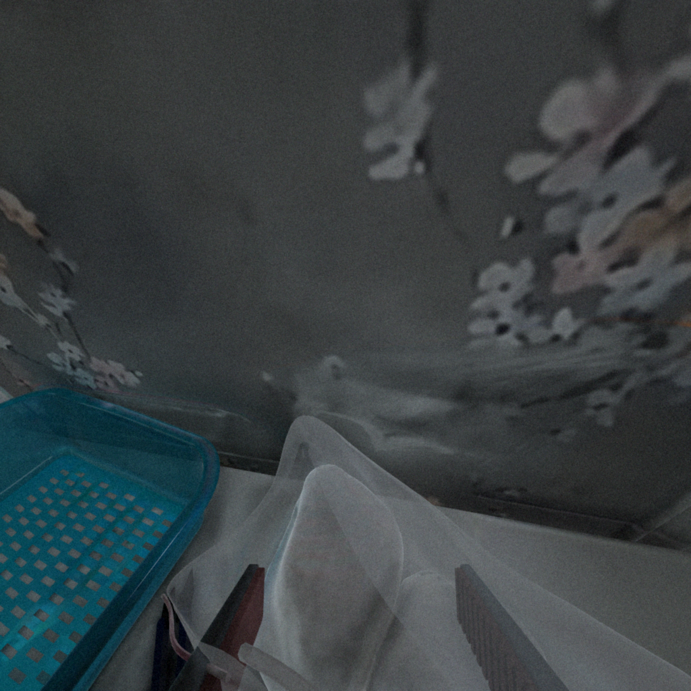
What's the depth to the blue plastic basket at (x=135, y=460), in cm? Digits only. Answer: 27.8
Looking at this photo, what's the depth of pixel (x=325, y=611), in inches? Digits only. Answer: 4.9
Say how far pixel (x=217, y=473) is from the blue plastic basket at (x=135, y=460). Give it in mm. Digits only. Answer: 136
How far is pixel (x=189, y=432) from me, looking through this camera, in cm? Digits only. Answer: 24.4
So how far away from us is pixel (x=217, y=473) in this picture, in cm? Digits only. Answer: 21.3
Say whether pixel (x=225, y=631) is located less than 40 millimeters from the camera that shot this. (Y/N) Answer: N.
